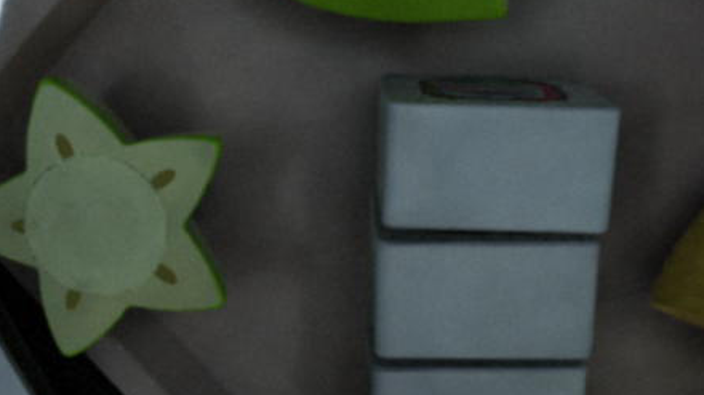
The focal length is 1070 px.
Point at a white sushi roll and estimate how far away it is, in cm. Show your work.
Pixel: (471, 144)
Opposite edges: (377, 150), (615, 156)
Size in pixels = √((615 - 377)² + (156 - 150)²) = 238 px
Real size ≈ 3.9 cm
Distance from the camera = focal length × real size / size in pixels = 1070 × 3.9 / 238 = 17.5 cm
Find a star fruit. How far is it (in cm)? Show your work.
Pixel: (90, 202)
Opposite edges: (25, 171), (227, 297)
Size in pixels = √((227 - 25)² + (297 - 171)²) = 238 px
Real size ≈ 4.1 cm
Distance from the camera = focal length × real size / size in pixels = 1070 × 4.1 / 238 = 18.4 cm
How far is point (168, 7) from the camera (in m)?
0.204
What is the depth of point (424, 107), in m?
0.171
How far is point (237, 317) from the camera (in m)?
0.222
